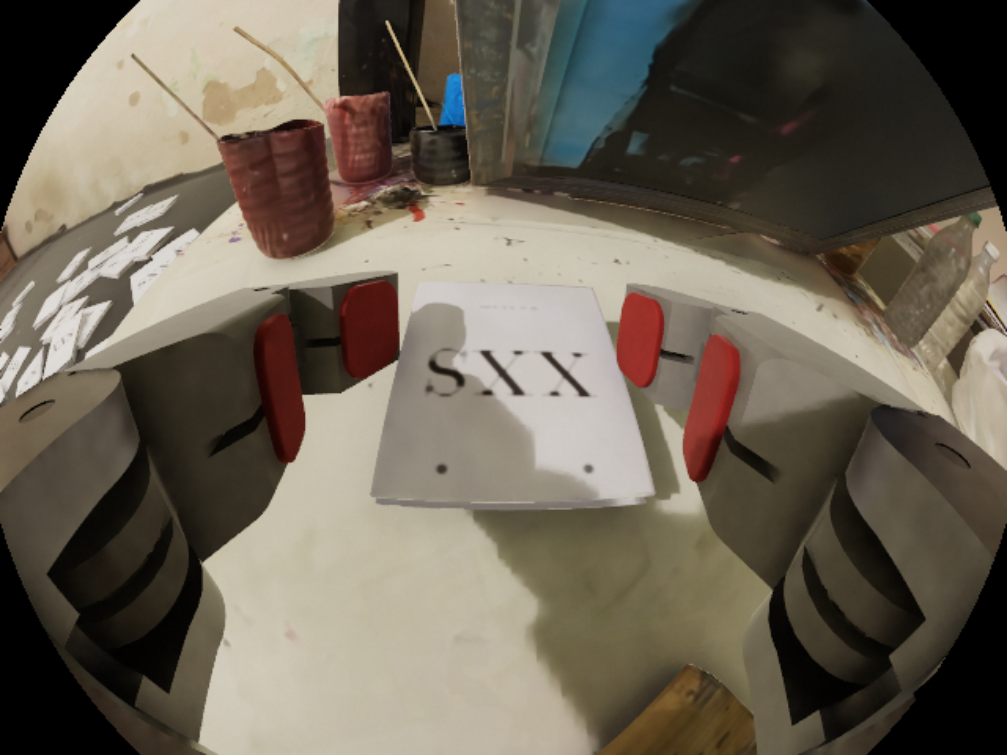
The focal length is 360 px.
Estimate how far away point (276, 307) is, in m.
0.067
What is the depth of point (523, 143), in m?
0.240
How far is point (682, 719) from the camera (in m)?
0.071
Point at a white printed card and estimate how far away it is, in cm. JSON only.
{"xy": [468, 365], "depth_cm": 13.6}
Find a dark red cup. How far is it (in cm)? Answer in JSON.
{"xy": [296, 180], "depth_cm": 20.5}
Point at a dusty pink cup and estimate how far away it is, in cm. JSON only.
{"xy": [351, 131], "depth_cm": 28.9}
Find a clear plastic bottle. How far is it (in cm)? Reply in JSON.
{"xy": [902, 309], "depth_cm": 25.3}
